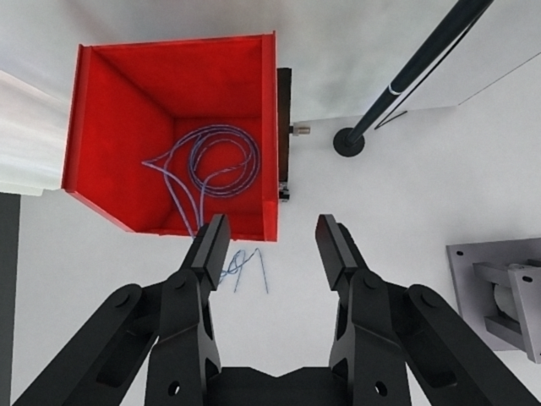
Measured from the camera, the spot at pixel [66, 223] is 64.1 cm away.
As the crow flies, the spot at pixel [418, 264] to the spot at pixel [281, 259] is 45.1 cm.
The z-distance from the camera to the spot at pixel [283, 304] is 55.6 cm.
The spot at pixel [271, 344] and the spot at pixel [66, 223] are 91.0 cm apart.
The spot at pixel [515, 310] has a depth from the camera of 45.7 cm.
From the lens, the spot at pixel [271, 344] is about 54.7 cm away.
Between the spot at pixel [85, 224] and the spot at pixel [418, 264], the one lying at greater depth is the spot at pixel [85, 224].
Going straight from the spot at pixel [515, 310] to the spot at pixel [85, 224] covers 144.5 cm.
